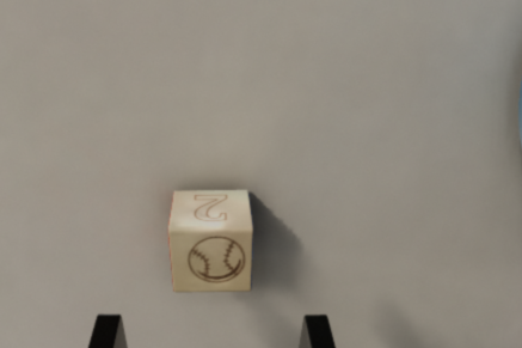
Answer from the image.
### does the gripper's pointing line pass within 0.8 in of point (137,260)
no

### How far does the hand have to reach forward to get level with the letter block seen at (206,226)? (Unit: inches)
1.4

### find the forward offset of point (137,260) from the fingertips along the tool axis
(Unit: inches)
2.5

